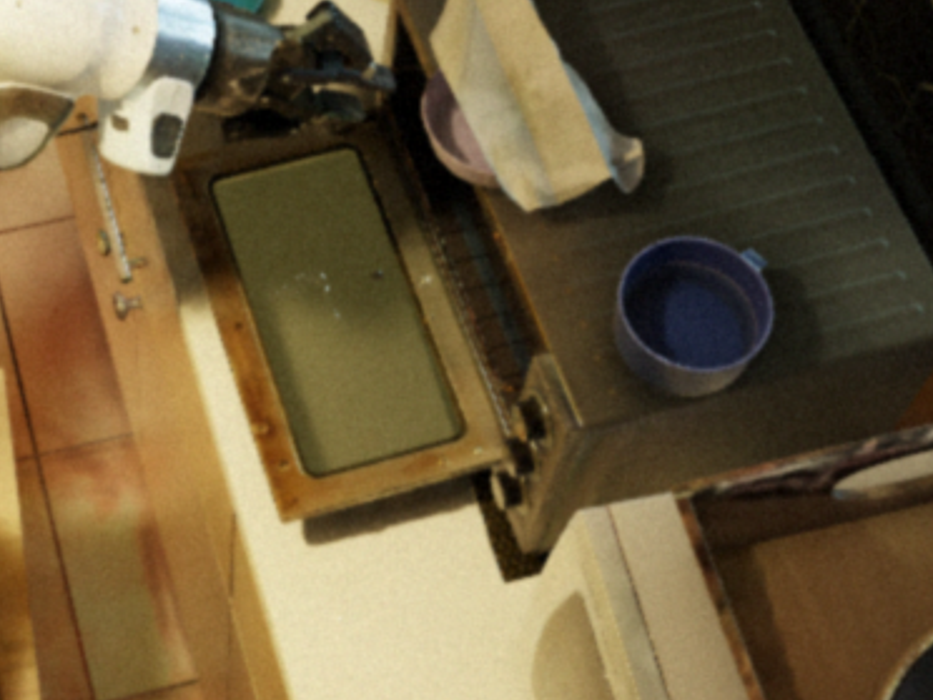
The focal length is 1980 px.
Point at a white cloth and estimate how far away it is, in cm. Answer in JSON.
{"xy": [548, 161], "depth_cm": 144.3}
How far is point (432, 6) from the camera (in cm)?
157.3
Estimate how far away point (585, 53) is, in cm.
155.3
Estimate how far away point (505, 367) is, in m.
1.62
